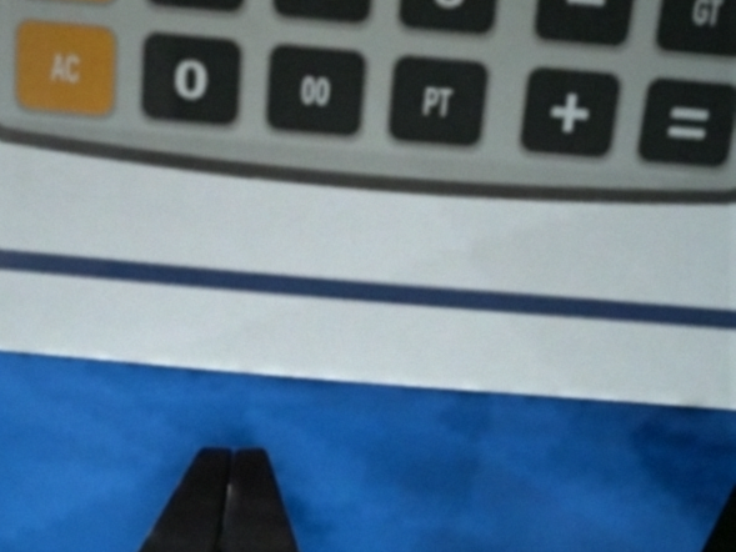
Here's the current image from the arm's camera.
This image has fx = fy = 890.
Compared with the fingertips, the surface at (471, 433) sits off to the side by 3 centimetres to the right.
The approach depth from the fingertips to the surface at (471, 433) is about 2 centimetres.
Measured at the fingertips, my distance to the surface at (387, 232) is 4 centimetres.
